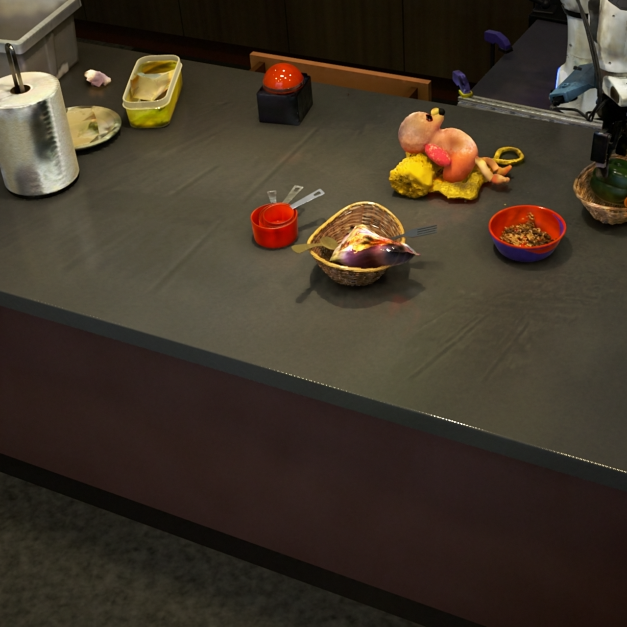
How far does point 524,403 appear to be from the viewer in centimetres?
184.5

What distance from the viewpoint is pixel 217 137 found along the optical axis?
2.59m

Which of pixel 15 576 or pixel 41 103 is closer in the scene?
pixel 41 103

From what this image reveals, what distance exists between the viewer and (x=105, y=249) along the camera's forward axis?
89.50 inches

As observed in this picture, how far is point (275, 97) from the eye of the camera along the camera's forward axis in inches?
101.46

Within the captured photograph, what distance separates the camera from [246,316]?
207.2 cm

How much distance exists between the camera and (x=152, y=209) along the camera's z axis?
2375 mm

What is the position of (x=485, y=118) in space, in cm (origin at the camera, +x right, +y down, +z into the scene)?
(37.7, -42.7, 257.0)

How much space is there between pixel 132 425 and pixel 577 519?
1.09 meters

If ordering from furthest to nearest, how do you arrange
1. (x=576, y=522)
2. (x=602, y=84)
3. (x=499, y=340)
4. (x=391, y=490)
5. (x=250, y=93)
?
1. (x=250, y=93)
2. (x=391, y=490)
3. (x=576, y=522)
4. (x=602, y=84)
5. (x=499, y=340)

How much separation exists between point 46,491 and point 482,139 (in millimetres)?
1450

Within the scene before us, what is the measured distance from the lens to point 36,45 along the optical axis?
274.6cm

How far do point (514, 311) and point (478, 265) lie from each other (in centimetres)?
14.9

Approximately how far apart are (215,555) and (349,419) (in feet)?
2.08

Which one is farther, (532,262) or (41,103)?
(41,103)

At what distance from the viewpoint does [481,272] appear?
2.13m

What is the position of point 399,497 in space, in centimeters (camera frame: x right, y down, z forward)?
(18.4, 39.1, 249.1)
